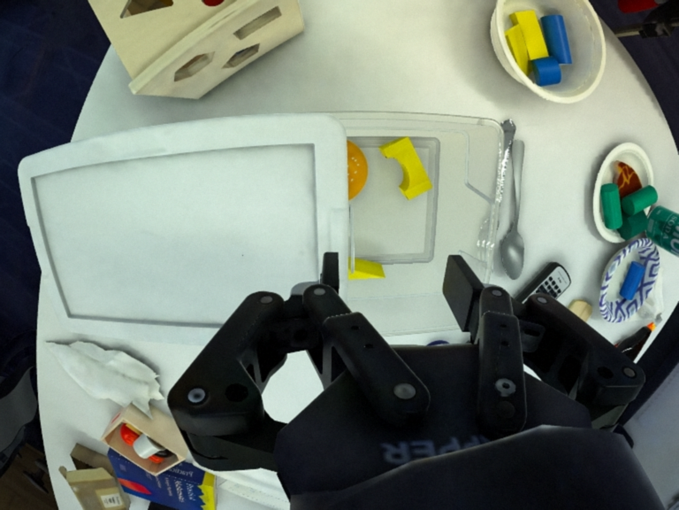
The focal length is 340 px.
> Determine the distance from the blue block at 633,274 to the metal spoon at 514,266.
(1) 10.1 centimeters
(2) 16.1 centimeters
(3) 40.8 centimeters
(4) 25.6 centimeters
4
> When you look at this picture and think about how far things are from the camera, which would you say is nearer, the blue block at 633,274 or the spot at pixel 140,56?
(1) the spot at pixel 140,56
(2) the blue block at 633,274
1
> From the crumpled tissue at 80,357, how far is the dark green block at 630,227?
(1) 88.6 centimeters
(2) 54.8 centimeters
1
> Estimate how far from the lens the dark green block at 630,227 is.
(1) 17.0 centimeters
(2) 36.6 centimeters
2
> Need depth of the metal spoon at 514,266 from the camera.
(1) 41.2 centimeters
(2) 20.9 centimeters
1
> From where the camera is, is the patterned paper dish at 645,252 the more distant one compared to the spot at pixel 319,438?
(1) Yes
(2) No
1
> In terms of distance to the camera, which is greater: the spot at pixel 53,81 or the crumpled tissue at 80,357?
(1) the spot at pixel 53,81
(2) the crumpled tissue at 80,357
1
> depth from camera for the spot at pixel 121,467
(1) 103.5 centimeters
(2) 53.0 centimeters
2
